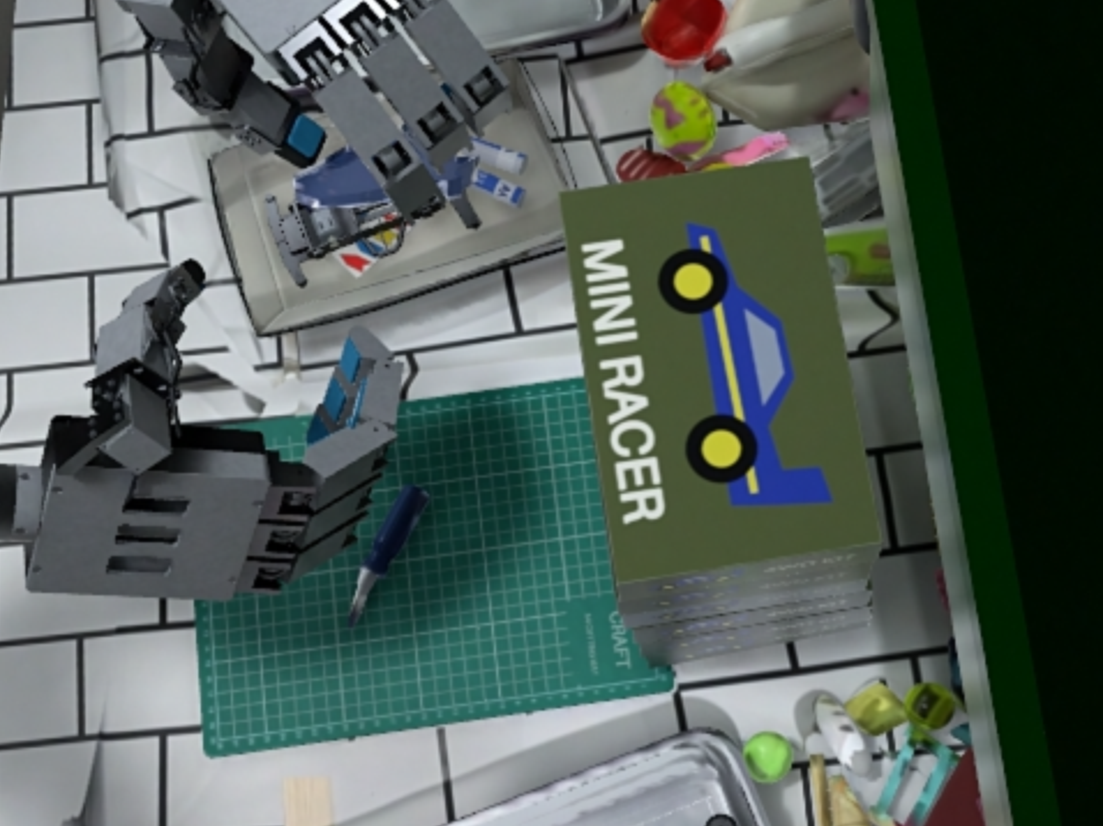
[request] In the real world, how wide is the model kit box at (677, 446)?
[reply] The model kit box at (677, 446) has a width of 0.14 m.
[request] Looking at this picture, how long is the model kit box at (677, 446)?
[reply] The maximum extent of the model kit box at (677, 446) is roughly 0.24 m.
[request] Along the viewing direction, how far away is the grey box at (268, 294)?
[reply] The image puts the grey box at (268, 294) at a depth of 1.43 m.
